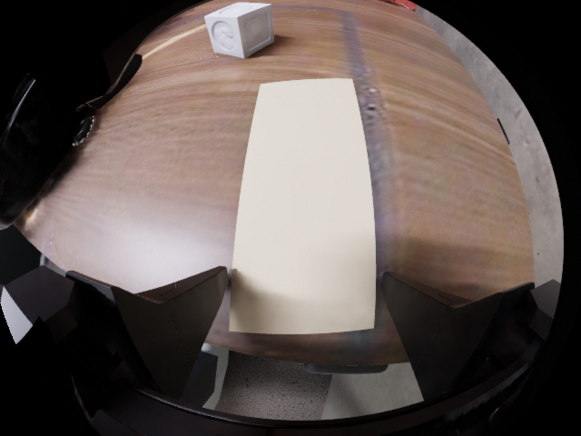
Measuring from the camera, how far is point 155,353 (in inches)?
1.82

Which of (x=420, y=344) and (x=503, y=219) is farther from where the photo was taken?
(x=503, y=219)

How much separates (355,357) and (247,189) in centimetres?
12.1

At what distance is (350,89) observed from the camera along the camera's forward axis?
0.511 ft

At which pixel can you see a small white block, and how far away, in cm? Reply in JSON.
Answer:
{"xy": [253, 30], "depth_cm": 15.2}

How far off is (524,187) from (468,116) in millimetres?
115

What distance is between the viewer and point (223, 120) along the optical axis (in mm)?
147

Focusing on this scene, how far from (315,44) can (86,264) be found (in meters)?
0.32

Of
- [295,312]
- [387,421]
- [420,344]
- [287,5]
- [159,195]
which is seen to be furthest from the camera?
[287,5]

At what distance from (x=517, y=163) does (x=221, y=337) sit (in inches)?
14.21

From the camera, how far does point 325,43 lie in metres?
0.19

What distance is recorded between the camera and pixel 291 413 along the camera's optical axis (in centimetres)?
71.6

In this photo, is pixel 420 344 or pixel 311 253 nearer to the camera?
pixel 420 344

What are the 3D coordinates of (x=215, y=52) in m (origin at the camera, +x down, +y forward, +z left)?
(-0.198, 0.182, 0.089)

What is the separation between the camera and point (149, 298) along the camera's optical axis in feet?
0.18

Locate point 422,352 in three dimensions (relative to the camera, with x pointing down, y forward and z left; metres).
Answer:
(0.056, 0.061, -0.055)

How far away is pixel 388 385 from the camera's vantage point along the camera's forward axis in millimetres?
341

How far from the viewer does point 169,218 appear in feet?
0.40
